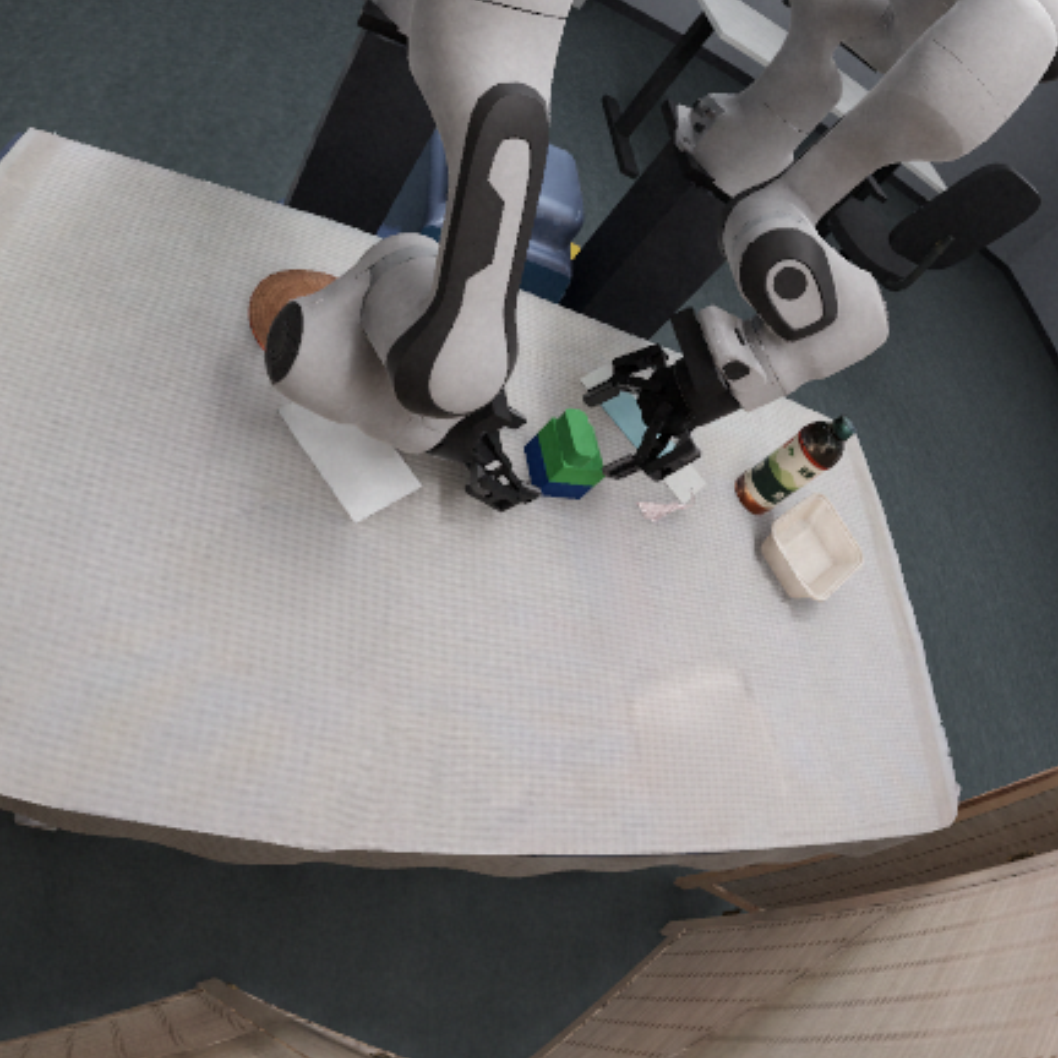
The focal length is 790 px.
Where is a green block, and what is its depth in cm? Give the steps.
Pixel: (579, 444)
Opposite edges: (561, 414), (579, 484)
Size in pixels = √((579 - 561)² + (484 - 414)²) = 72 px
True size ≈ 8.2 cm
Depth = focal length × true size / size in pixels = 790 × 8.2 / 72 = 90.0 cm
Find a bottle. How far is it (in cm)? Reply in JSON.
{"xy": [794, 454], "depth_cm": 98.1}
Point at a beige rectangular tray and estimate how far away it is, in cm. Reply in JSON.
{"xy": [799, 564], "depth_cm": 105.6}
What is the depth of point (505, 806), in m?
0.66
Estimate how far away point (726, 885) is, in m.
1.42
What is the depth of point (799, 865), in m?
1.27
